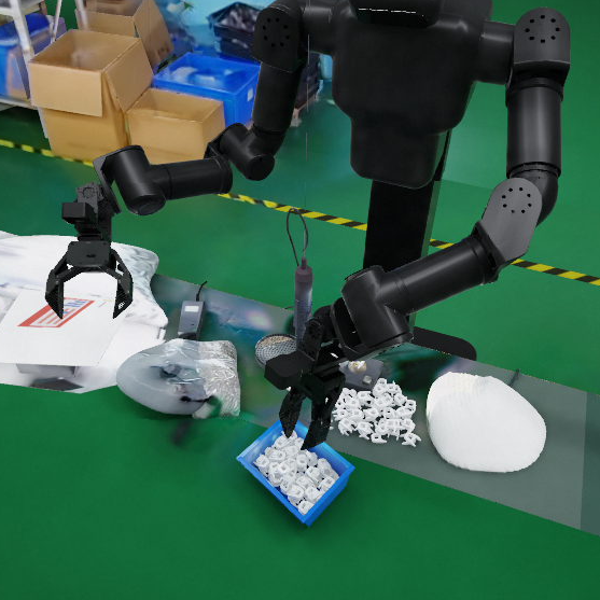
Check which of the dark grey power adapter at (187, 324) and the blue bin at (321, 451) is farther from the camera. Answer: dark grey power adapter
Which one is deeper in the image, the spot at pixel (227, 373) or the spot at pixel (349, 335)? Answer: spot at pixel (227, 373)
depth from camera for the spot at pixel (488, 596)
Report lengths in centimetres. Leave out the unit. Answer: 105
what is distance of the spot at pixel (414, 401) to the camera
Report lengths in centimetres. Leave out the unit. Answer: 135
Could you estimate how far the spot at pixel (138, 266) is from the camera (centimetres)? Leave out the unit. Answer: 164
